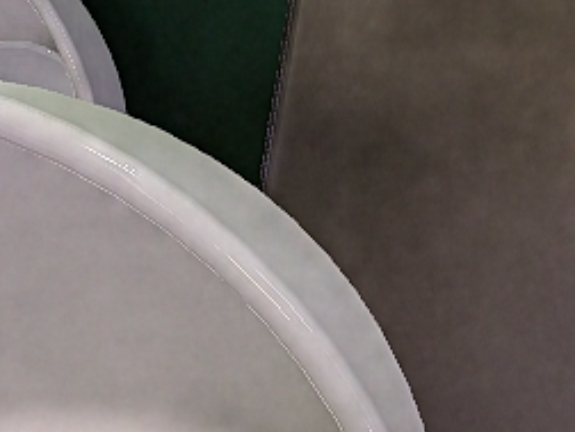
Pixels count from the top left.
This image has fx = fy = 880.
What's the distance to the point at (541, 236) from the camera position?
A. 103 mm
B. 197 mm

B.

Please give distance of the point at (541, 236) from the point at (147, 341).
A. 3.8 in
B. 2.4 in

A.

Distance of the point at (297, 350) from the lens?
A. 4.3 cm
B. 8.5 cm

B.

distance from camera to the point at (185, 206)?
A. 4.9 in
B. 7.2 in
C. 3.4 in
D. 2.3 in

C.

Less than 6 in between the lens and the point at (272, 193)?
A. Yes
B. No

B.

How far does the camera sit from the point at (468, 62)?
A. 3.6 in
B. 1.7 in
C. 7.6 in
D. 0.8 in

C.

